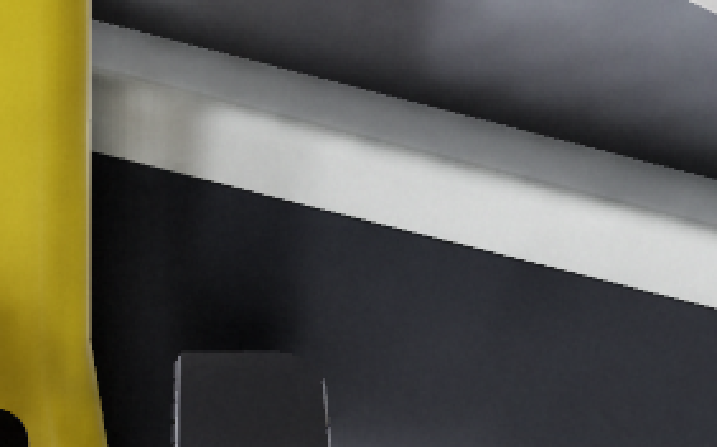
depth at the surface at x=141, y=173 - 121 mm.
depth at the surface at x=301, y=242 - 123 mm.
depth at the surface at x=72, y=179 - 113 mm.
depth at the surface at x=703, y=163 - 138 mm.
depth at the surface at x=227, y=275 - 123 mm.
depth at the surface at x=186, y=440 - 98 mm.
